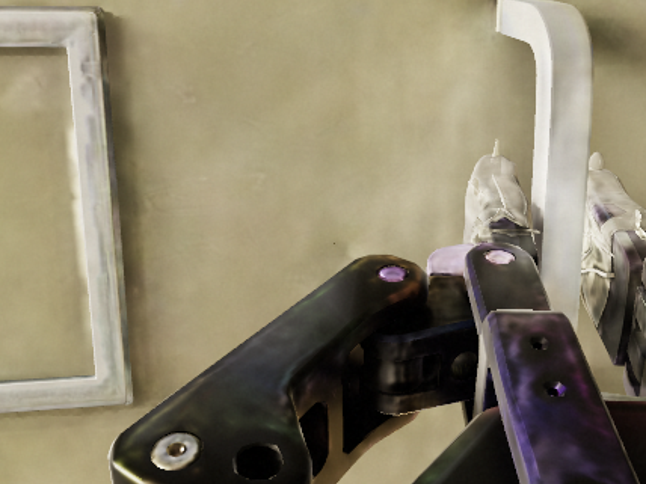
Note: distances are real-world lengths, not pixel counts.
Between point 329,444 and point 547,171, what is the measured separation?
0.225 feet

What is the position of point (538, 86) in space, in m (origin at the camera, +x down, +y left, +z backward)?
(-0.031, -0.042, -0.147)

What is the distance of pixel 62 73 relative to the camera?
6.38 inches

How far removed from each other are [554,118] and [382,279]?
0.165ft

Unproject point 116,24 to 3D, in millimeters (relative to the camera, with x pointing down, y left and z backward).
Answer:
(-45, 43, -160)

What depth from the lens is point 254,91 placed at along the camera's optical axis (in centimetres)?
16.7

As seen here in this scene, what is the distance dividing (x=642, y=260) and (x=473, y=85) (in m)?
0.06

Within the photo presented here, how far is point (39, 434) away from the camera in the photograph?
0.611 feet

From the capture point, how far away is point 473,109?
0.566 feet

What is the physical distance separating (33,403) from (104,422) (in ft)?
0.05

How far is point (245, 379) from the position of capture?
0.334 ft

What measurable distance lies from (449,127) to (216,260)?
6.1cm

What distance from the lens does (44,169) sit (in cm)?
16.8

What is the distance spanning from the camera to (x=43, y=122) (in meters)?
0.17

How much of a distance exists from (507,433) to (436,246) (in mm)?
94

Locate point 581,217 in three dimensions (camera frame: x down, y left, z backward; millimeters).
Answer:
(-5, -52, -150)

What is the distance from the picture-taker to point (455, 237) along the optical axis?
0.18 metres

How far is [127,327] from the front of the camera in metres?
0.18
